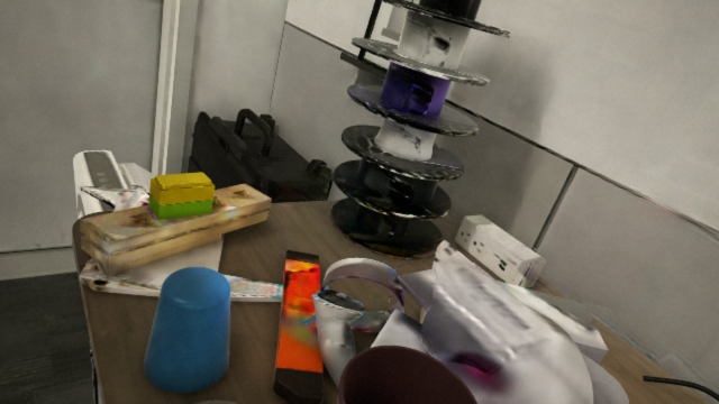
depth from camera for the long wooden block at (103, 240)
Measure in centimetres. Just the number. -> 46.4
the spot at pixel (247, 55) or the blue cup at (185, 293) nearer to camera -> blue cup at (185, 293)
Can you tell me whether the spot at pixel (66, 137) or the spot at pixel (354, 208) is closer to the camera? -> spot at pixel (354, 208)
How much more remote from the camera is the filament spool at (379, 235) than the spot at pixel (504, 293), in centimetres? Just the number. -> 21.2
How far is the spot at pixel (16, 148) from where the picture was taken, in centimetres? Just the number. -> 133.9
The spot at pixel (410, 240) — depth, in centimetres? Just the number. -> 73.7
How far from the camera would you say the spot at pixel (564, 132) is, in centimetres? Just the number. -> 70.8
